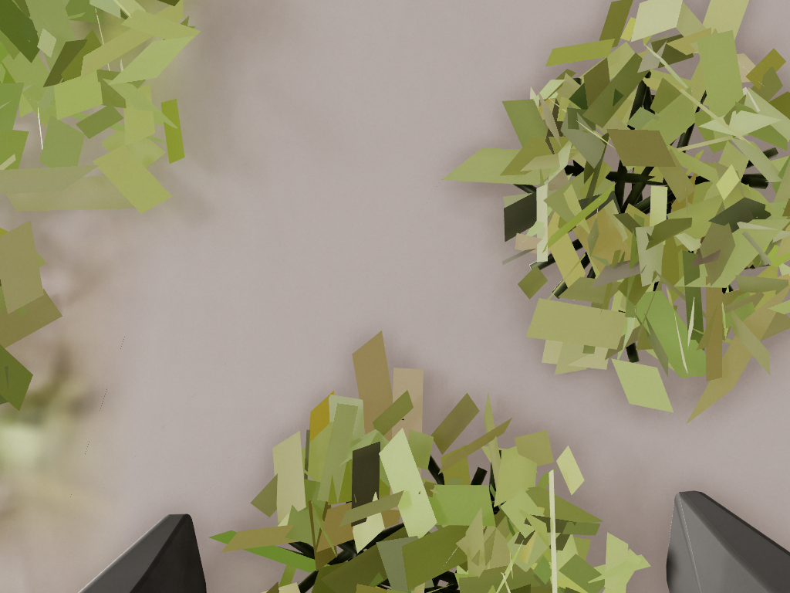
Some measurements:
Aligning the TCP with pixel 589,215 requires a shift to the right.
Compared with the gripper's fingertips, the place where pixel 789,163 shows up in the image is higher.
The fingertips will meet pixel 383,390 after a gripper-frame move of 0.6 centimeters left, 1.5 centimeters up and 1.1 centimeters forward.
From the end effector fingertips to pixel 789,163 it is 6.4 centimeters.
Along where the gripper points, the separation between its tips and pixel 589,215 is 1.9 centimeters.
